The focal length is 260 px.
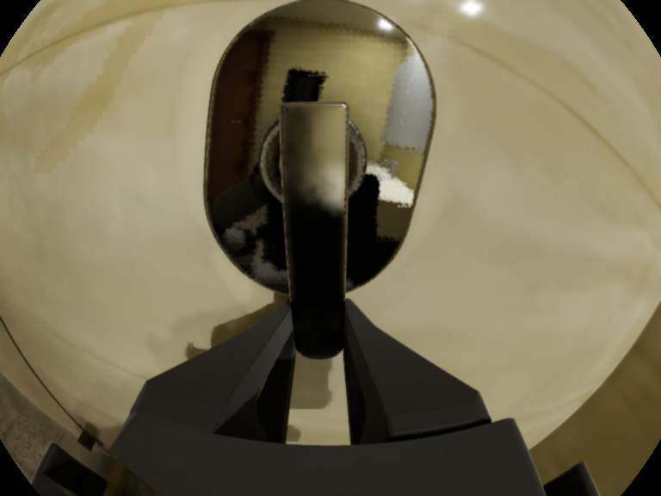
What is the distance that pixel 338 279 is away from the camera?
88 millimetres

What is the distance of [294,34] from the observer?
8.3 cm

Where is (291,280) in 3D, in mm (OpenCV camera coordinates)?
(-13, 11, 88)

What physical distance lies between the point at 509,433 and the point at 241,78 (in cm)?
13.7

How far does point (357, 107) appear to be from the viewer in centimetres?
9.8

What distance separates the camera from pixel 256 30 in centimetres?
8.1

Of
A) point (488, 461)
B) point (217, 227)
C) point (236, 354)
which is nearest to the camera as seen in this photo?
point (488, 461)

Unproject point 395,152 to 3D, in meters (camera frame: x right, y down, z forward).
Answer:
(0.028, -0.041, 0.107)

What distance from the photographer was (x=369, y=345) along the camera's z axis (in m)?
0.062

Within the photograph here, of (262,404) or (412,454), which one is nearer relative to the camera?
(412,454)

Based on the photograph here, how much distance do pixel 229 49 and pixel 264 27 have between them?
18 millimetres

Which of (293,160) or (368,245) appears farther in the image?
(368,245)

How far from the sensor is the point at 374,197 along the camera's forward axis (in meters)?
0.116

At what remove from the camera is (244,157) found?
10.7cm

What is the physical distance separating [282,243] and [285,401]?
2.83 inches

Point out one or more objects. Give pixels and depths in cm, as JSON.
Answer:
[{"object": "chrome shower valve lever", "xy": [318, 158], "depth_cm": 7.1}]

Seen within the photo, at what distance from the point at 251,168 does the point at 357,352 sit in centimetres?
8.7

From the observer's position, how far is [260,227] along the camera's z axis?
4.77 inches
